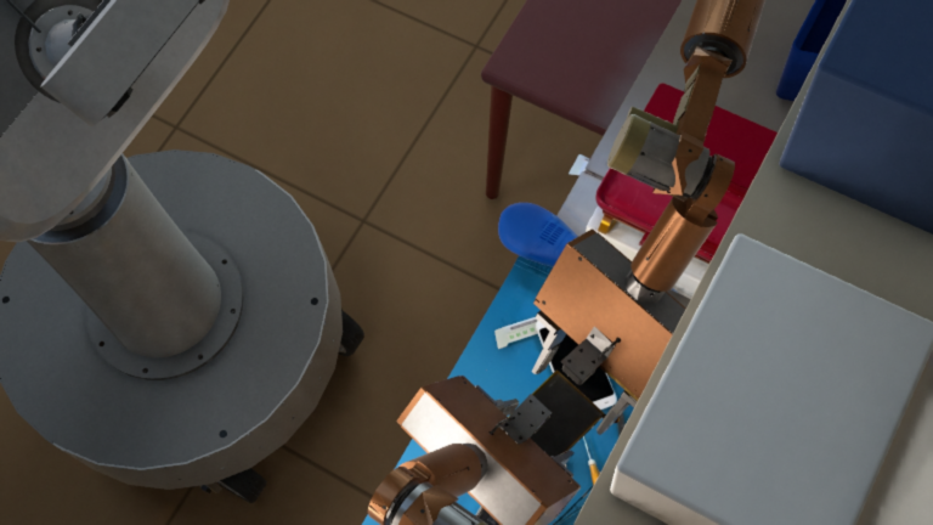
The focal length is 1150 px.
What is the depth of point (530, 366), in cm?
132.1
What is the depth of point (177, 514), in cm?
204.1
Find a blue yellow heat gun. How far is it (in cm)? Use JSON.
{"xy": [522, 231], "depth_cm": 134.4}
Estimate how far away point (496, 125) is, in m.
1.988
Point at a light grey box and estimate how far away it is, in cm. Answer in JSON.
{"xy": [786, 410], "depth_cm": 66.8}
